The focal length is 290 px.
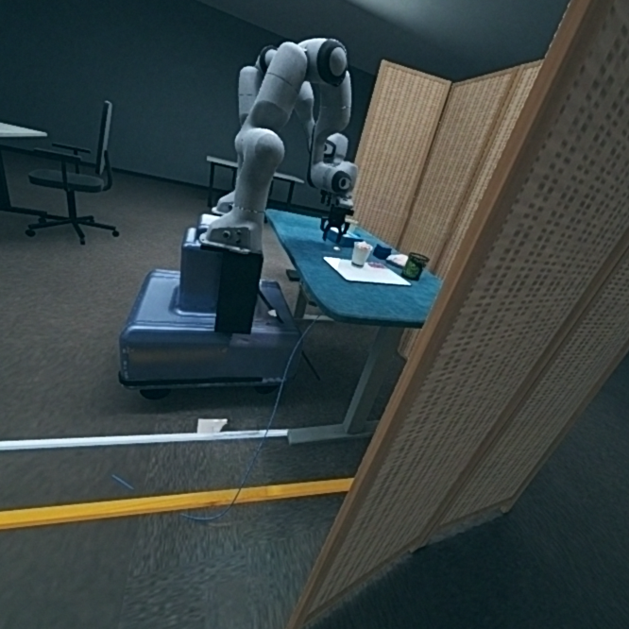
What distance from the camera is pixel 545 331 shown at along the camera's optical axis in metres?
0.590

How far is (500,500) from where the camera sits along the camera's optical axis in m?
1.161

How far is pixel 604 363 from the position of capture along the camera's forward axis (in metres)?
0.880

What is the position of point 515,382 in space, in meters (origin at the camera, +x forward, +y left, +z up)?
(0.661, -0.448, -0.145)

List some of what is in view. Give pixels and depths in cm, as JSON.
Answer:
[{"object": "whiteboard", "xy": [339, 265], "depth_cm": 114.6}]

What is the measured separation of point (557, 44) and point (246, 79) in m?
1.313

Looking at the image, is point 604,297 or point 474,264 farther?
point 604,297

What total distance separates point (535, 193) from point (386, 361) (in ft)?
3.003

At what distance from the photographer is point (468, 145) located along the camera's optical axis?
5.263 feet

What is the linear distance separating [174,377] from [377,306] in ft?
2.811

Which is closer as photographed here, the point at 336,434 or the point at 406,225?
the point at 336,434

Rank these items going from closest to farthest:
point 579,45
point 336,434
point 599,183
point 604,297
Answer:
point 579,45 → point 599,183 → point 604,297 → point 336,434

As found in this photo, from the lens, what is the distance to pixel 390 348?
1150mm

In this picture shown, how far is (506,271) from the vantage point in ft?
1.256

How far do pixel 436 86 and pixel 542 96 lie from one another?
6.650 ft

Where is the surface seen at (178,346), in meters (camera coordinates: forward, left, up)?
(1.127, 0.519, -0.111)

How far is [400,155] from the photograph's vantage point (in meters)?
1.918

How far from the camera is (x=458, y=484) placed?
857mm
